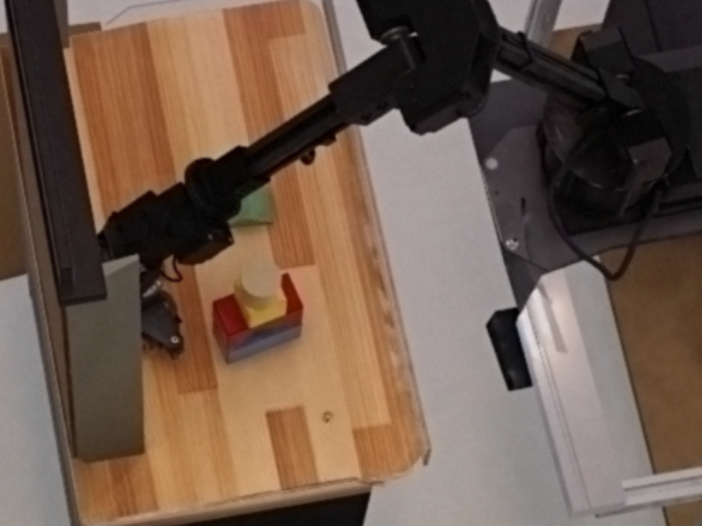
[request] Give your best guess for how wide the natural wood cylinder is. Measure in meters. Reply in plain English.
[reply] I'd say 0.03 m.
[request] In the actual world, the red arch block at (230, 310) is how far from the natural wood cylinder at (254, 285) in meters? Reply in plain English.
[reply] About 0.06 m apart.
[request] How far into the scene is the red arch block at (230, 310), counting from the camera in meters? Reply in plain English.
[reply] Approximately 2.14 m.
